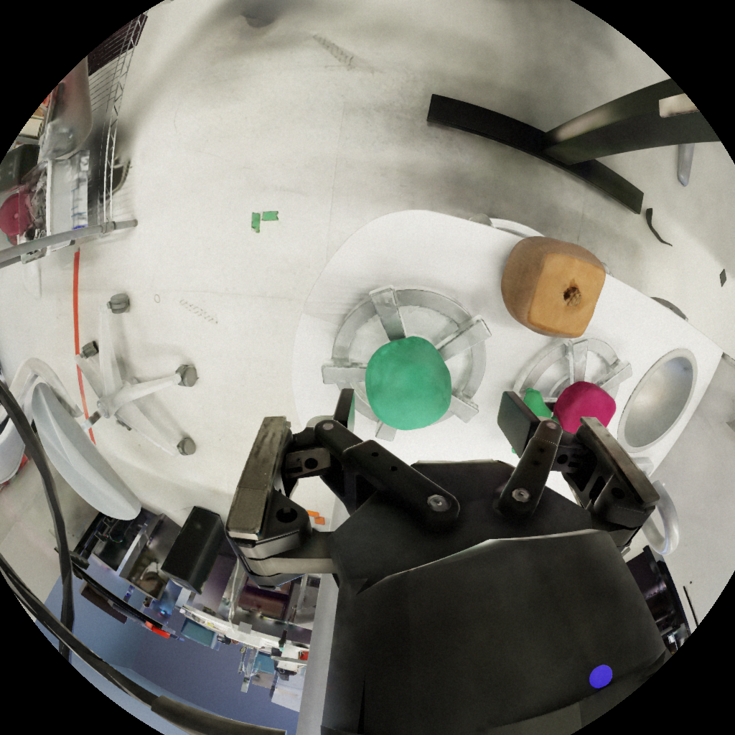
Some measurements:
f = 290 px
From this vantage point, how far off is the black box at (197,547)? approx. 105.4 centimetres
I need to know which is nearer the camera, the light grey office chair at (102,487) or point (578,282). point (578,282)
Compare point (651,419) with the orange brown block at (558,286): which one is closer to the camera? the orange brown block at (558,286)
What's the depth of the tap spout at (664,507) in this frame? approx. 15.8 centimetres
Of point (77,253) and the green ball at (395,368), which has the smaller depth? the green ball at (395,368)
From this vantage point, how far off is point (525,283)? approx. 16.5 centimetres
